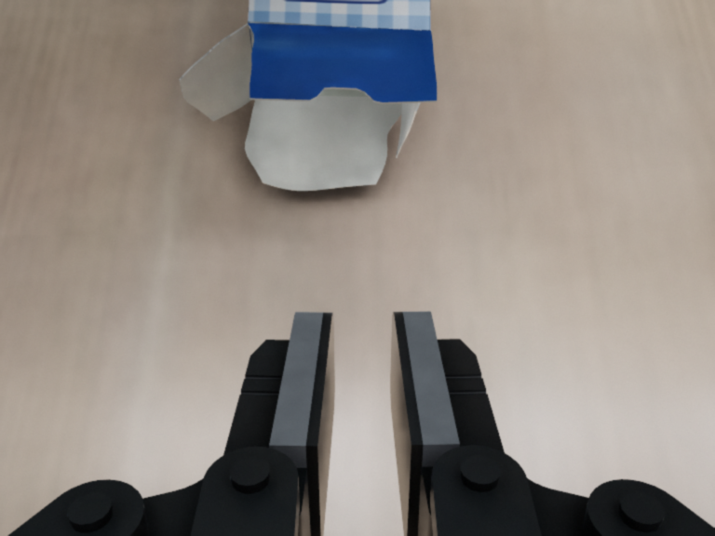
the depth at the long open blue box near [309, 88]? [centimetres] Answer in a sentence.
In this image, the depth of the long open blue box near [309, 88] is roughly 19.0cm.
How far into the scene is the surface at [529, 461], counting from the camera? [centimetres] Answer in a sentence.
The surface at [529, 461] appears at a camera distance of 21.4cm.
How far does the surface at [519, 287] lie from the point of view of this shot? [centimetres] Answer in a sentence.
The camera's distance to the surface at [519, 287] comes out to 23.9cm.
Check: the surface at [680, 333] nearer than 30cm to camera?
Yes.
Estimate the real-world distance between the surface at [519, 287] and the long open blue box near [309, 88]. [centimetres] Answer in a sentence.
The real-world distance between the surface at [519, 287] and the long open blue box near [309, 88] is approximately 9.9cm.
Tell me how far into the scene the surface at [196, 233] sits, measured from the camera. [centimetres] Answer in a sentence.
The camera sees the surface at [196, 233] at a depth of 24.7cm.
